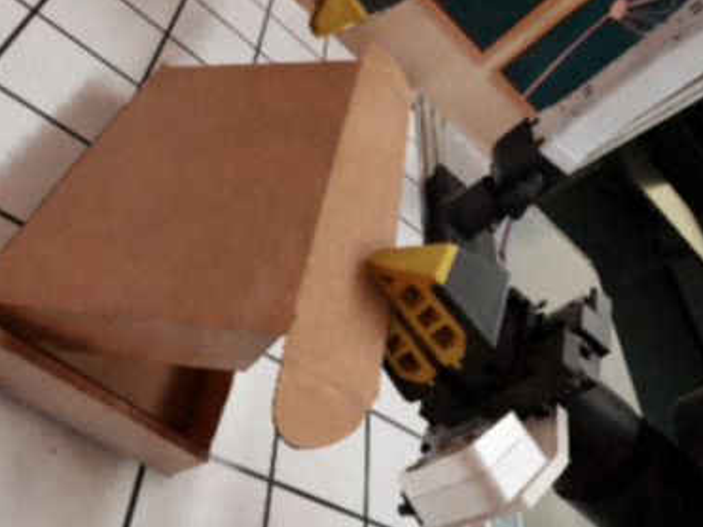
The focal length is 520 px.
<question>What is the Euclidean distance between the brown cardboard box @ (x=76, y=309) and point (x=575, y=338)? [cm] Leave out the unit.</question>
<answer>21.7</answer>
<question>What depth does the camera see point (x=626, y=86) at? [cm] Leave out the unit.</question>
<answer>61.9</answer>
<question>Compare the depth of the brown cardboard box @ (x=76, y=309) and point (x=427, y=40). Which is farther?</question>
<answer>point (x=427, y=40)</answer>
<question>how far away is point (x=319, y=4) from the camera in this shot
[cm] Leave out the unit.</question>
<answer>48.3</answer>
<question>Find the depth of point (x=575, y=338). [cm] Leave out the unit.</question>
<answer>24.1</answer>
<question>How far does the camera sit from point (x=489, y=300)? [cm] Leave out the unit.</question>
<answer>25.6</answer>
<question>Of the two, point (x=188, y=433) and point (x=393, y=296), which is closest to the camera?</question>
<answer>point (x=393, y=296)</answer>
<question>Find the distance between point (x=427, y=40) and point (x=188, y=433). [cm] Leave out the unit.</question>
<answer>80.0</answer>
